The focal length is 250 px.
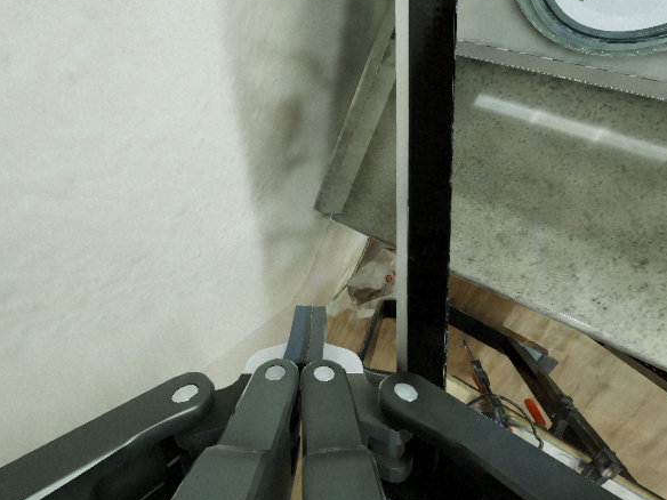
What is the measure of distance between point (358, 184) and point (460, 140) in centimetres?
16.4

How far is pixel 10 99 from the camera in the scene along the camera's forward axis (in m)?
0.08

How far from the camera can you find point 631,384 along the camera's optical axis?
1.07 m

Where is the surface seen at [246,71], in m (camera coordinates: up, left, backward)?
(0.110, 0.054, -0.157)

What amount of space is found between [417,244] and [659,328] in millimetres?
440

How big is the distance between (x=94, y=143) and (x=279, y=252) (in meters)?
0.23

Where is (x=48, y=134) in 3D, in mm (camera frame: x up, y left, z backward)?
(42, 103, -90)

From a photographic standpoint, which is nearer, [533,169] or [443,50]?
[443,50]

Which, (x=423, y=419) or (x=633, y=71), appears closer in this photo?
(x=423, y=419)

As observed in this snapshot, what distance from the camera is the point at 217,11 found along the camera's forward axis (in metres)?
0.13

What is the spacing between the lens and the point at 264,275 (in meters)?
0.31

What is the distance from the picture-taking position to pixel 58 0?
0.262 ft

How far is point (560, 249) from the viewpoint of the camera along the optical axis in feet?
1.20

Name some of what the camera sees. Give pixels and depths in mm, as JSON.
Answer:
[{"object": "round glass dish", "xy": [541, 26], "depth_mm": 294}]

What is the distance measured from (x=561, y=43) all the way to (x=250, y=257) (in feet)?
1.36

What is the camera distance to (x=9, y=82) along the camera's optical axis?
7.7cm

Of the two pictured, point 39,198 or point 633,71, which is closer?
point 39,198

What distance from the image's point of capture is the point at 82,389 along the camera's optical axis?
0.14 metres
